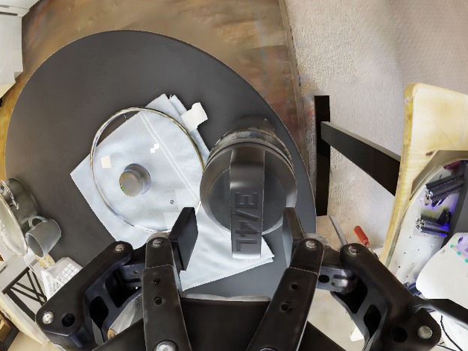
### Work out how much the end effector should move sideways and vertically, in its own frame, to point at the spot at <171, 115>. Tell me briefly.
It's 137 millimeters left and 55 millimeters up.

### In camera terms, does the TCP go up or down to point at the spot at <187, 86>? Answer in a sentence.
For pointing at the spot at <187, 86>, the required shift in the wrist image is up.

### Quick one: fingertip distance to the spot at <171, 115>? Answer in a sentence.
Measured from the fingertips, the spot at <171, 115> is 298 millimeters away.

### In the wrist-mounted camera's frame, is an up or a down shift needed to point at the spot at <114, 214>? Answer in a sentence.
From the wrist cam's viewpoint, getting the tool on the spot at <114, 214> means going down.

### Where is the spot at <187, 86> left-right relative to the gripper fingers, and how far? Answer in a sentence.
Compared with the fingertips, the spot at <187, 86> sits off to the side by 106 millimeters left.

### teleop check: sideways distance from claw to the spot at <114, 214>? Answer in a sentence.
The side offset from the fingertips to the spot at <114, 214> works out to 312 millimeters left.

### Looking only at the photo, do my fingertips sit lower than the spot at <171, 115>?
Yes.

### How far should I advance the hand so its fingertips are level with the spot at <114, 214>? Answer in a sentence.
The spot at <114, 214> lies ahead of the gripper tips, along the gripper axis, by 262 millimeters.

